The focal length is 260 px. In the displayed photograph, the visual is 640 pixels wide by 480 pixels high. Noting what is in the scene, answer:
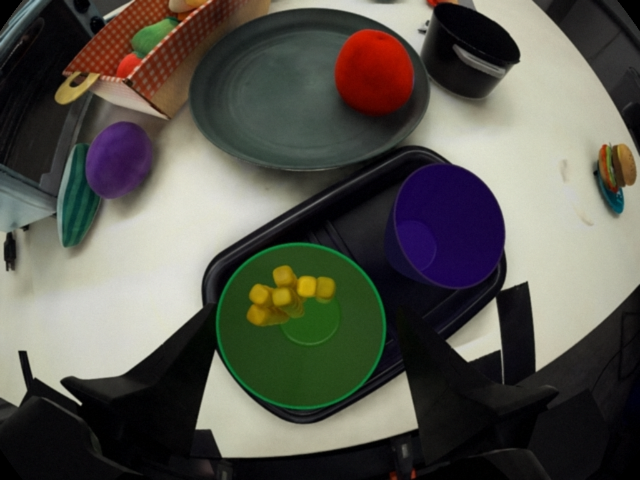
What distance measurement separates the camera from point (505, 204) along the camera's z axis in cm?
23.2

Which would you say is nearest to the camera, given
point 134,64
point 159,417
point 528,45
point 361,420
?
point 159,417

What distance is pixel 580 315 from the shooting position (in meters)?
0.20

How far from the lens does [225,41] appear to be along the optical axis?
0.785 ft

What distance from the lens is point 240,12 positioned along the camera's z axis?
230 mm

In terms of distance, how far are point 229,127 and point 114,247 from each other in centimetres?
17.9

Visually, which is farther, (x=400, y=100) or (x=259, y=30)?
(x=259, y=30)

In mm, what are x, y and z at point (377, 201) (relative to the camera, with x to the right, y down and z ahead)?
(51, -34, 229)

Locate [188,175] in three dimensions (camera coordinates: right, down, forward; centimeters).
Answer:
(-13.2, -6.4, 23.7)

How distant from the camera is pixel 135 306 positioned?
211 mm

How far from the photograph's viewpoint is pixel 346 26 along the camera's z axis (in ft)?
0.85

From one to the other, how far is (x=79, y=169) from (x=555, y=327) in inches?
22.18

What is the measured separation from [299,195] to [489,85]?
256 millimetres

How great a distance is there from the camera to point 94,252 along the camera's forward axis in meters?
0.22

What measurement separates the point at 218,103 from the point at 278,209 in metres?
0.14

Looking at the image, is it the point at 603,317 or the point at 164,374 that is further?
the point at 603,317

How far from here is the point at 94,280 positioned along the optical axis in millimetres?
215

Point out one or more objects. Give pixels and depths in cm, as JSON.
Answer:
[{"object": "toy chip", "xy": [289, 303], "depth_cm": 13.7}, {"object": "purple plush toy", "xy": [132, 148], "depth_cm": 19.5}, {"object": "red toy", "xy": [367, 63], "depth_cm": 17.8}, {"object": "purple cup", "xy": [441, 239], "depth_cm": 21.1}, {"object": "toy hamburger", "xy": [608, 179], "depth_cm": 21.5}, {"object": "black pot", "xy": [471, 60], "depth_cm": 18.4}]
